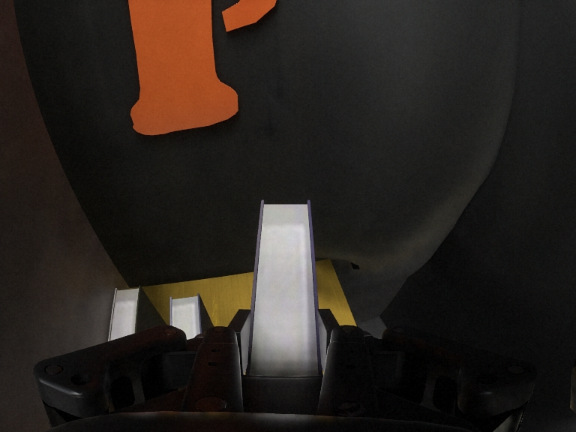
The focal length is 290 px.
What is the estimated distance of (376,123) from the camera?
26.8cm

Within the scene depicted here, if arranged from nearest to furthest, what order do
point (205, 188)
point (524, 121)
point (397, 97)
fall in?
1. point (397, 97)
2. point (524, 121)
3. point (205, 188)

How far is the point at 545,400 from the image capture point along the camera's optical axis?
0.33m

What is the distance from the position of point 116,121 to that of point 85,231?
19.0 centimetres

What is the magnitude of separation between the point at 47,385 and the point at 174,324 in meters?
0.26

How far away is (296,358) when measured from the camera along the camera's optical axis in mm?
125

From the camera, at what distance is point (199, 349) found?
71 millimetres

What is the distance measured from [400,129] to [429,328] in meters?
0.87

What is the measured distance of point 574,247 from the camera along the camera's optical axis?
0.35m

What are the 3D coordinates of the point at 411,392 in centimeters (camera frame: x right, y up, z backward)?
(4.5, -6.4, -8.5)

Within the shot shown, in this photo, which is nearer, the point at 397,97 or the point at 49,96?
the point at 397,97

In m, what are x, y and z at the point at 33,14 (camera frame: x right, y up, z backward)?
(-0.316, 0.250, -0.197)

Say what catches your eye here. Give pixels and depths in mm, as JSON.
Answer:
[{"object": "purple book", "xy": [283, 246], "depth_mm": 178}]

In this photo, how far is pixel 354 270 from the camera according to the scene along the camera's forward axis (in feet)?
2.03

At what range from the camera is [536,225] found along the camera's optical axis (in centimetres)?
36.9

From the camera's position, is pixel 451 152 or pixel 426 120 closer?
pixel 426 120

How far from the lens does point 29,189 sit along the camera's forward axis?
16.6 centimetres

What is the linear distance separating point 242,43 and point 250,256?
16.05 inches
